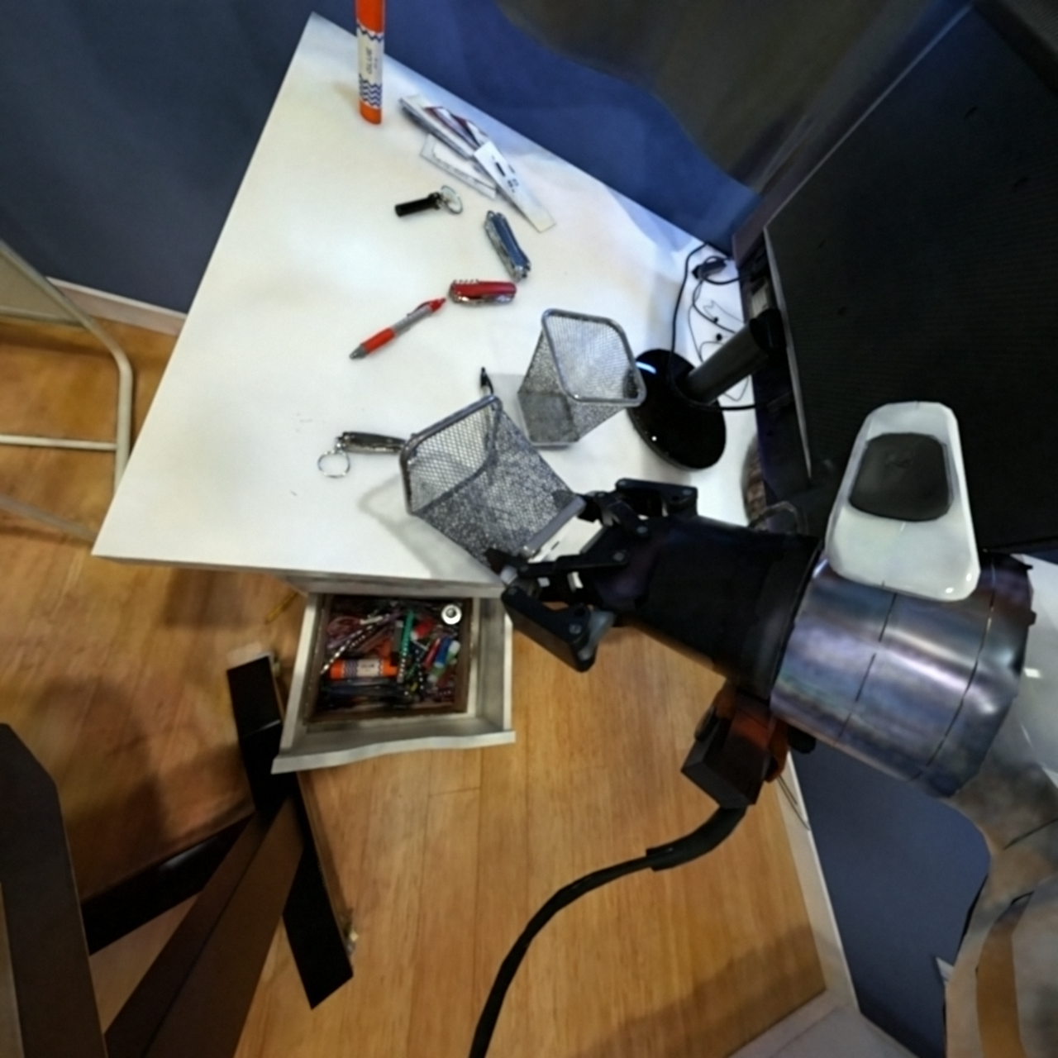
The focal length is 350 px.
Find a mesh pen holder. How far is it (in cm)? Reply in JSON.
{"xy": [555, 411], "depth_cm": 43.1}
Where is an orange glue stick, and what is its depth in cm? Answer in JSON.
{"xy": [373, 90], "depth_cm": 42.0}
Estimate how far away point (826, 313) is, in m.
0.329
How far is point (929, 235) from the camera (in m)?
0.268
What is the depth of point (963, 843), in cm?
90.7
